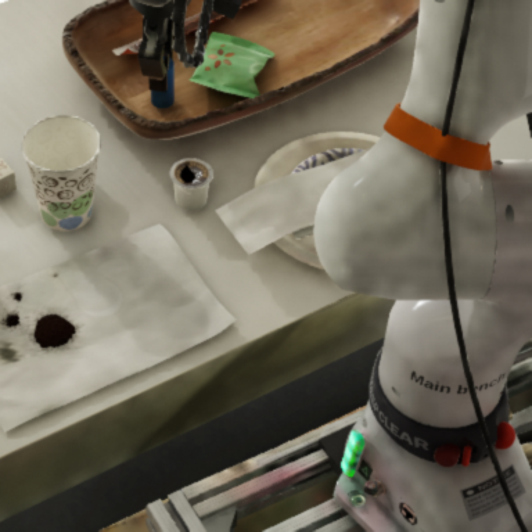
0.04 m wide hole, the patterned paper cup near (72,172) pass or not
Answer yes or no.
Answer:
No.
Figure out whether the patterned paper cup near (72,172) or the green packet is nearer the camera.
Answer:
The patterned paper cup.
